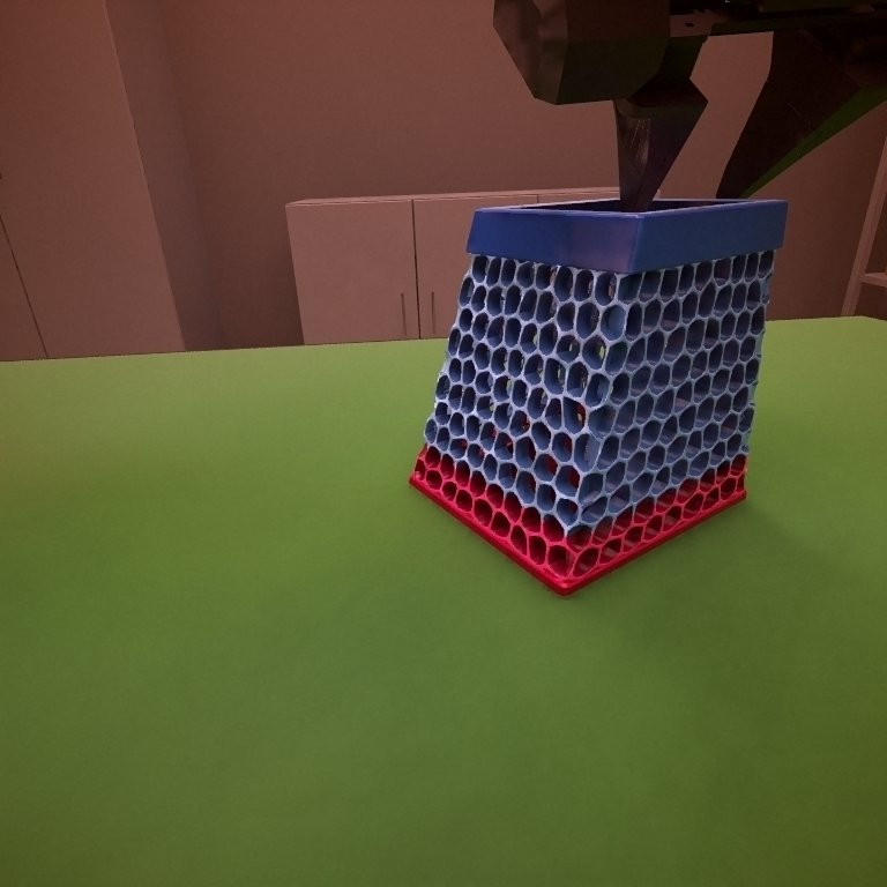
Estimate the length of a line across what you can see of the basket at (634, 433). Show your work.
Real size ≈ 15.2 cm
Opposite edges: (443, 364), (755, 409)
Size in pixels = sqrt((755 - 443)^2 + (409 - 364)^2) = 315 px
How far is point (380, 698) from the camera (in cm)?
19.9
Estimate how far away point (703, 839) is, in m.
0.15
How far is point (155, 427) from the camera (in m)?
0.43
